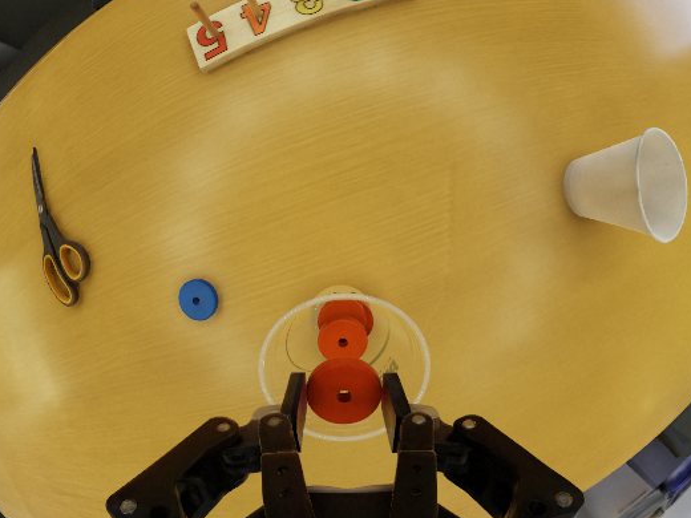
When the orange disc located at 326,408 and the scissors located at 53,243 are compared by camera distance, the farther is the scissors.
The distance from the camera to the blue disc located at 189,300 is 0.256 m.
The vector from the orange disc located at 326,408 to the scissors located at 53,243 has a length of 0.335 m.
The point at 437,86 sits 0.243 m from the camera.
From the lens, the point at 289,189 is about 0.254 m away.
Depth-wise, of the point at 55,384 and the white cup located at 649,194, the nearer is the white cup located at 649,194.
